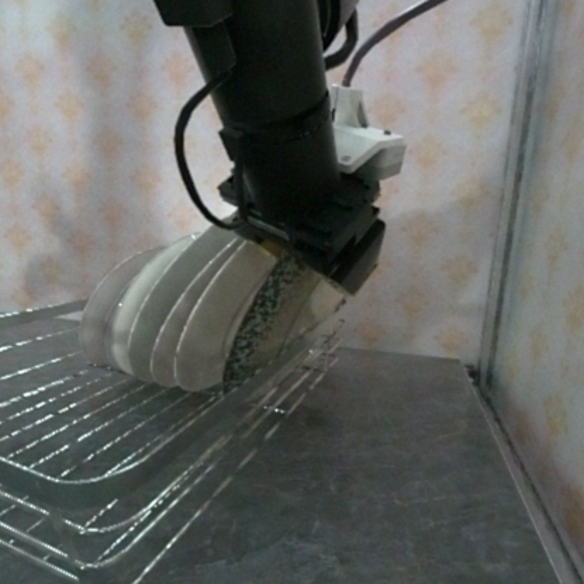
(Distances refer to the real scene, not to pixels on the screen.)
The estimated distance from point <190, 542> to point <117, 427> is 18.6 centimeters.
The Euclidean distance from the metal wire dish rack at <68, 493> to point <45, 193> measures 73.5 centimeters.
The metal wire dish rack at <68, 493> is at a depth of 17.6 centimeters.
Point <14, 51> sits 70.6 centimeters from the camera.
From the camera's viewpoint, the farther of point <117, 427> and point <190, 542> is point <117, 427>.
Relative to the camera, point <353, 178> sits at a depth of 21.3 centimeters.
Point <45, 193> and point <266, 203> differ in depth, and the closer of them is point <266, 203>.
